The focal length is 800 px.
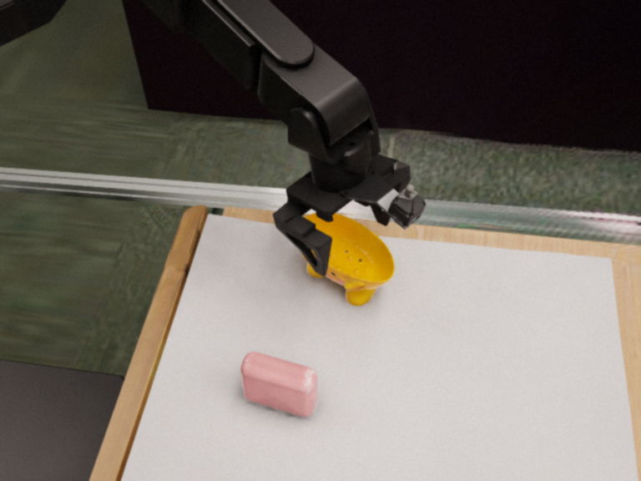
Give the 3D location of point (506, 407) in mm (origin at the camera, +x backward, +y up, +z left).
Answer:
(-829, -172, -191)

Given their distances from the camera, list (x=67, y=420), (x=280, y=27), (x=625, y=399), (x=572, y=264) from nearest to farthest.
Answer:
(x=280, y=27) < (x=625, y=399) < (x=572, y=264) < (x=67, y=420)

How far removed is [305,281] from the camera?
3.102 feet

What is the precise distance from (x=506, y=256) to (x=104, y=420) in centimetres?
67.4

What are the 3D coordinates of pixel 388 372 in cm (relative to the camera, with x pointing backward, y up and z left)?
(-86.0, -14.1, -7.3)

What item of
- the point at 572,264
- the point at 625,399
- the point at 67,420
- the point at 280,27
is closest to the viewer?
the point at 280,27

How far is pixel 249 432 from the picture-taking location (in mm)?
818

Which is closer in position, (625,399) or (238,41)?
(238,41)

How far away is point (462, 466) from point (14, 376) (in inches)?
32.07

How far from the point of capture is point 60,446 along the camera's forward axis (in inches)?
47.87

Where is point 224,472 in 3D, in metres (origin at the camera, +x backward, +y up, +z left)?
(-0.791, -0.228, 0.095)

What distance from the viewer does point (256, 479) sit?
0.784 metres

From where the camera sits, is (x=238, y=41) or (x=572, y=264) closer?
(x=238, y=41)

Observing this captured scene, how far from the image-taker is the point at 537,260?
0.956 m

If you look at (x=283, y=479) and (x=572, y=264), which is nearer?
(x=283, y=479)

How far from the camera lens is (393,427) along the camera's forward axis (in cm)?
81.7

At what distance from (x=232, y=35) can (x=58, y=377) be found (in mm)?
745

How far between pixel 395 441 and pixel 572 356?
219 millimetres

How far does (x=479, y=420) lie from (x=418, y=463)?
3.17 inches

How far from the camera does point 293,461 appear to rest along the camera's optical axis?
79.6 cm

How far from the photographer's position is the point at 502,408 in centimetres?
82.8

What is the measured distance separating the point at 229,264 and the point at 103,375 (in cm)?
45.1

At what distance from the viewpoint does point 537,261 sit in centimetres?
95.5
